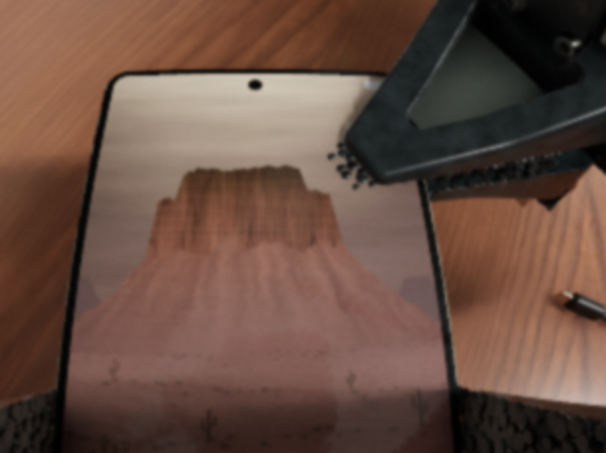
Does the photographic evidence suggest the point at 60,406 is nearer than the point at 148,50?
Yes

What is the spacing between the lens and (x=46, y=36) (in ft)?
0.726

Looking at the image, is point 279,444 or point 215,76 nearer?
point 279,444

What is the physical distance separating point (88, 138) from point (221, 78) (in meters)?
0.115

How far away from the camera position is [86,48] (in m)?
0.223

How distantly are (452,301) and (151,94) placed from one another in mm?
156

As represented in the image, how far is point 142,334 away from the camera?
8.6 cm

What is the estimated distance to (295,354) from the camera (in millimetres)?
88

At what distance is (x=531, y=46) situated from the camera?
11.5 cm

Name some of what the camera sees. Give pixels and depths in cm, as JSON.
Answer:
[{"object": "phone", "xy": [310, 362], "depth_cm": 8.8}]

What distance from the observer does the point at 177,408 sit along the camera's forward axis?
0.081m

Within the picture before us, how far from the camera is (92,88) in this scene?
0.700ft

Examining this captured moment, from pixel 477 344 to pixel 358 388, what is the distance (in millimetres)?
134

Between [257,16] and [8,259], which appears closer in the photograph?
[8,259]

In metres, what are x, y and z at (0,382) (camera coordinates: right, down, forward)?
(-0.110, 0.061, 0.149)

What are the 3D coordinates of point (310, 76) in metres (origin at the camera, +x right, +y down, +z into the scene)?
(0.002, -0.038, 0.119)

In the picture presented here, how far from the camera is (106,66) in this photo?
0.221 meters
